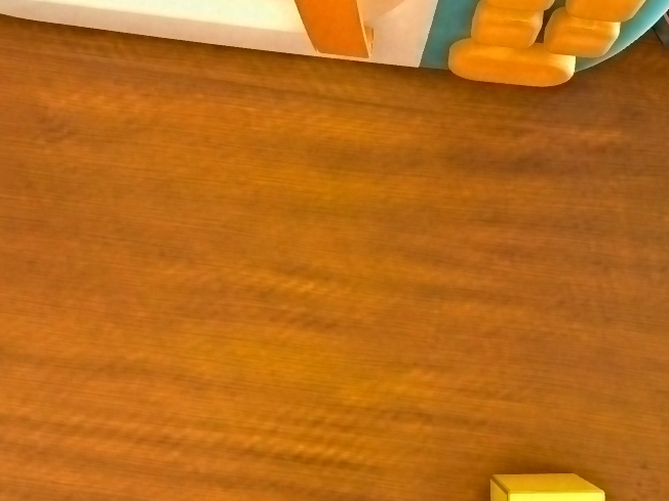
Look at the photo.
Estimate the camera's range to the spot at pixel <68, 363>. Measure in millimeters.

241 millimeters

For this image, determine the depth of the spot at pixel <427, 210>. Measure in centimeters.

24.4 centimeters

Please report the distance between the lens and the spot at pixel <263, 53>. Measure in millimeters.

253 millimeters

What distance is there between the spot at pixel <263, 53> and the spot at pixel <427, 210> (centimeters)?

7.8 centimeters

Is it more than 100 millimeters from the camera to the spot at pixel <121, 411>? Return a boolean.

true

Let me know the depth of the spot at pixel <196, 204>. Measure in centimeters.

24.7 centimeters

